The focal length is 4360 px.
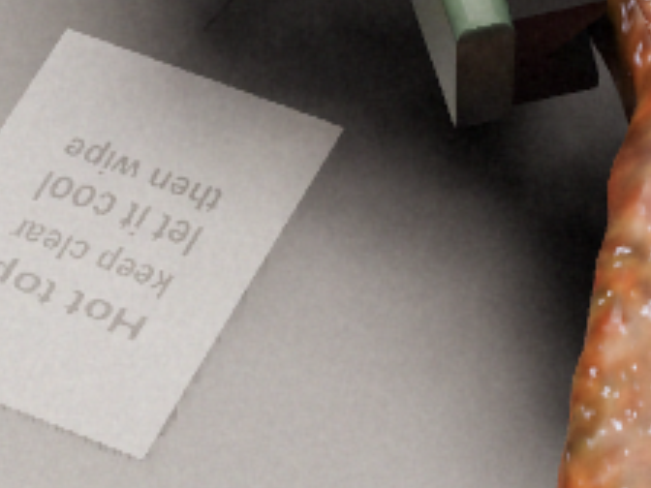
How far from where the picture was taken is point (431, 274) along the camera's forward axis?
0.380 m

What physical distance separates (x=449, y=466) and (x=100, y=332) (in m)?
0.034

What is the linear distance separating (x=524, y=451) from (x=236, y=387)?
0.085 ft

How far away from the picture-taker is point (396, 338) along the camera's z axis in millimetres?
377

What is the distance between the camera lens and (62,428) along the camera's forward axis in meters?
0.376

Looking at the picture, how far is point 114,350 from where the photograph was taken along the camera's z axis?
0.379 m

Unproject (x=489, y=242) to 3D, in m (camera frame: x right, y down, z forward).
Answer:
(0.014, 0.000, 0.382)

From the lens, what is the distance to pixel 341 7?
39.8 centimetres

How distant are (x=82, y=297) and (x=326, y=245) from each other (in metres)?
0.022

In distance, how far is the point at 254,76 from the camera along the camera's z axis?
1.294 feet

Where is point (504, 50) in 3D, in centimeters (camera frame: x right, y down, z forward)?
(1.4, -1.5, 34.1)

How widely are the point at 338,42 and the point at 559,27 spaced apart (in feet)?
0.186

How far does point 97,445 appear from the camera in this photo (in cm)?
37.4

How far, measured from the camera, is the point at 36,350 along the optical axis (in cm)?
38.0

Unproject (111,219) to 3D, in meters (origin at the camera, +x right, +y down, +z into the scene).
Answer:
(-0.019, -0.002, 0.387)

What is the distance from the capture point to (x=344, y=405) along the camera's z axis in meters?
0.374
